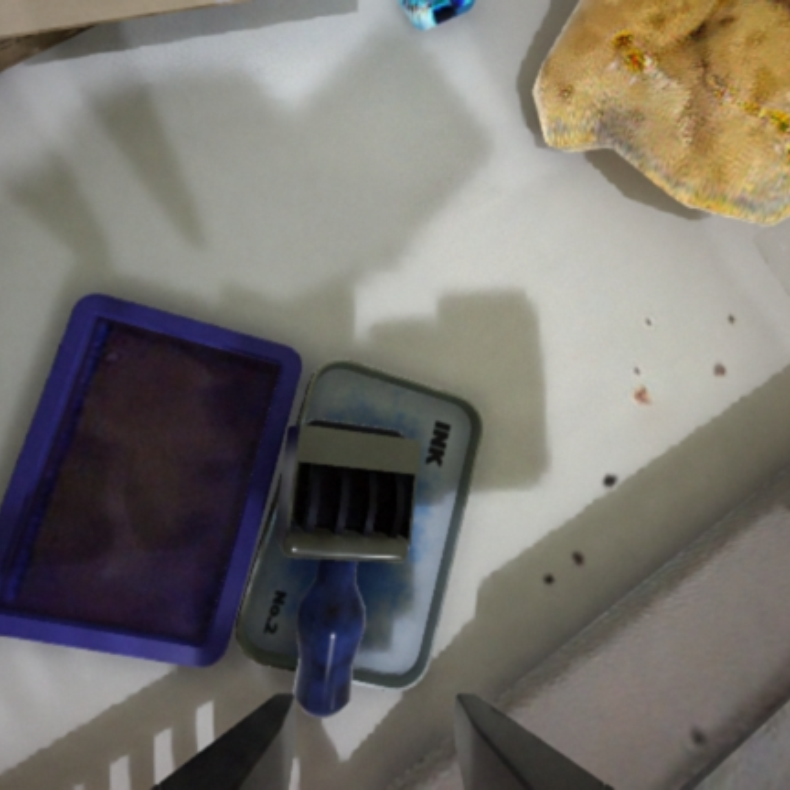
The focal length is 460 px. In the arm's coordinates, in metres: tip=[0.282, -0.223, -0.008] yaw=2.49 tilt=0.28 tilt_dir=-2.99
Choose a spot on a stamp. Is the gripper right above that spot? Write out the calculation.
Stamp: at (372, 505)
Where the gripper would land: (342, 630)
Gap right in the picture ≈ 0.009 m
Gap up in the picture ≈ 0.037 m
Picture right, in the arm's axes = (cos(yaw), sin(yaw)) = (cos(2.49), sin(2.49)) = (-0.795, 0.606)
Picture up, in the arm's axes = (-sin(yaw), cos(yaw)) = (-0.606, -0.795)
Move = gap right × picture right + gap up × picture up = 0.009 × (-0.795, 0.606) + 0.037 × (-0.606, -0.795) = (-0.030, -0.024) m
Goal = tip + move = (0.282, -0.223) + (-0.030, -0.024) = (0.252, -0.247) m
Length of the move = √((-0.030)² + (-0.024)²) = 0.038 m
Lined up (within 0.02 m)? 0.038 ≥ 0.02, so no
